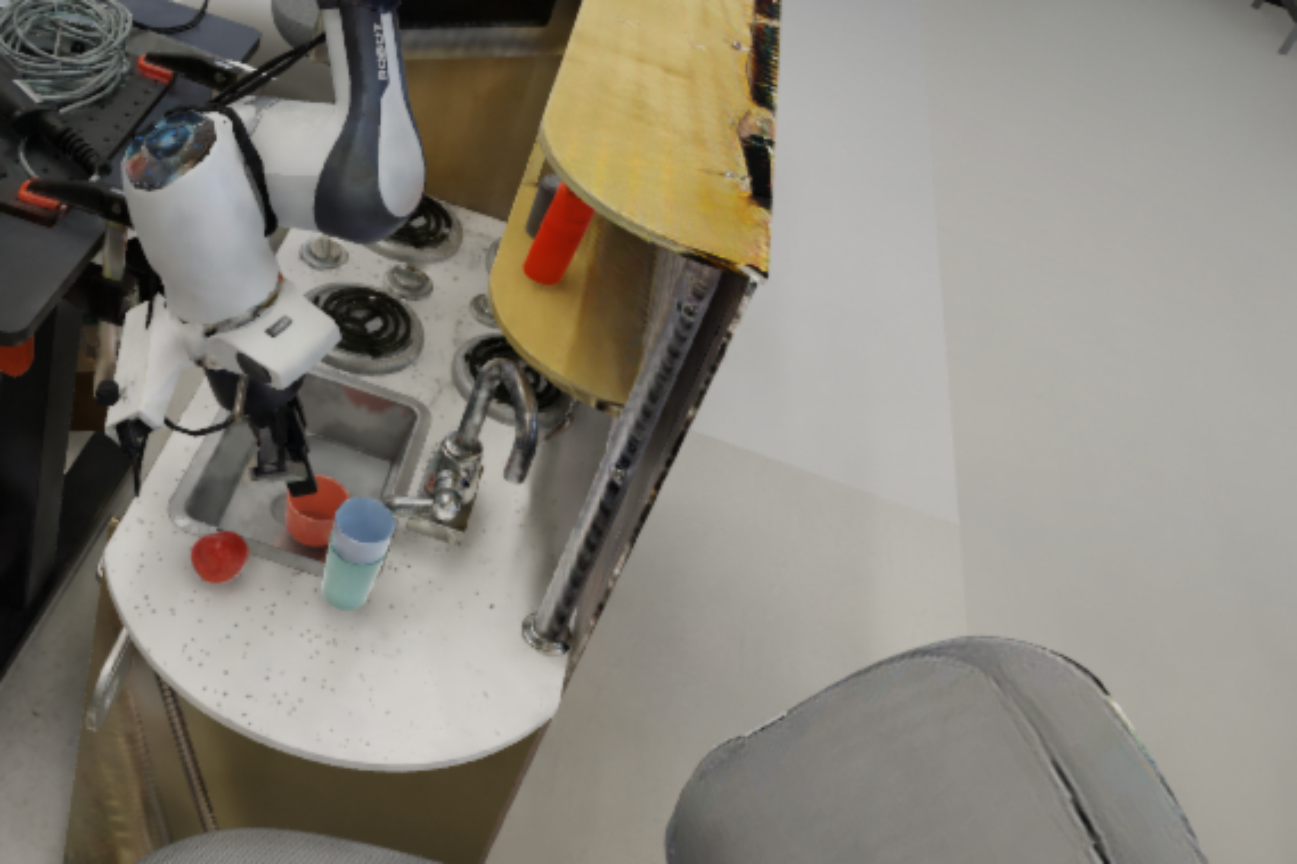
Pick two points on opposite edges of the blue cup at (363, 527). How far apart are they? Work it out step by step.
Physical size: about 5.5 cm
Edge pixels: (363, 497), (363, 565)
Size in pixels = 565 - 497 = 68 px
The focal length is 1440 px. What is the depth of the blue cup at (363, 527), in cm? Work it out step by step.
Distance from the camera = focal length * physical size / size in pixels = 1440 * 5.5 / 68 = 116.5 cm
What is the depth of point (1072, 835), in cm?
78.3
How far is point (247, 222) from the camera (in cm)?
101.3
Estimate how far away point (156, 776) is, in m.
1.367
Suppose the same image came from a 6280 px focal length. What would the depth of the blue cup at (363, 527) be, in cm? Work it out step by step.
Distance from the camera = focal length * physical size / size in pixels = 6280 * 5.5 / 68 = 507.9 cm
